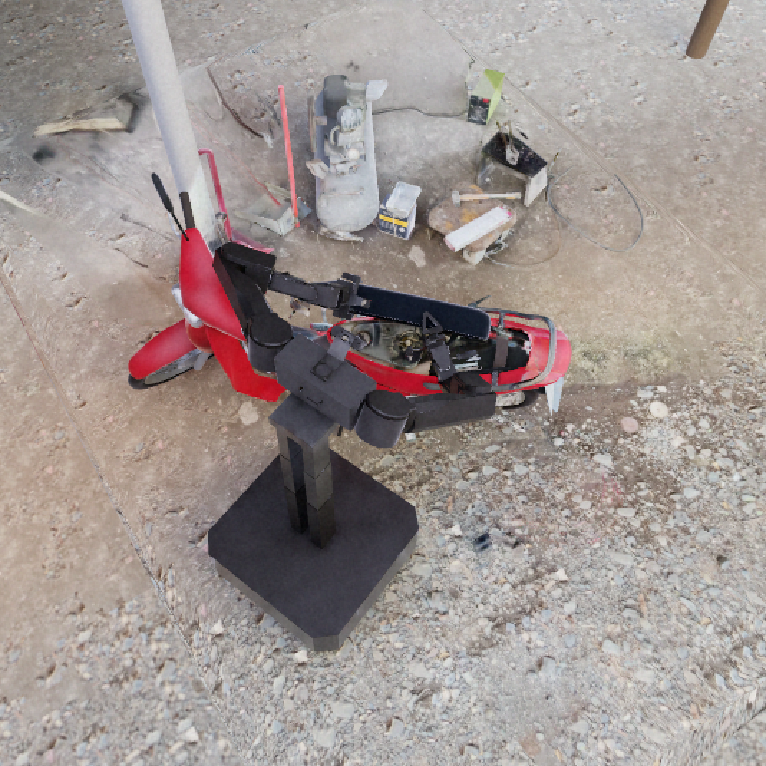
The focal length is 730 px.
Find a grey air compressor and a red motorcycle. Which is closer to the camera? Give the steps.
Grey air compressor: pixel (346, 190), depth ≈ 340.7 cm
Red motorcycle: pixel (204, 332), depth ≈ 252.6 cm
Depths: 252.6 < 340.7
Closer to the camera: red motorcycle
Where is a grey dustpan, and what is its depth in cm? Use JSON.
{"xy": [274, 217], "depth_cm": 380.2}
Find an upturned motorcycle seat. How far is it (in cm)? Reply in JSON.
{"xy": [386, 303], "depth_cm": 236.8}
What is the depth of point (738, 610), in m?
2.69
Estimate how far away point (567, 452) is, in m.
3.06
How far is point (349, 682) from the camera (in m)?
2.61
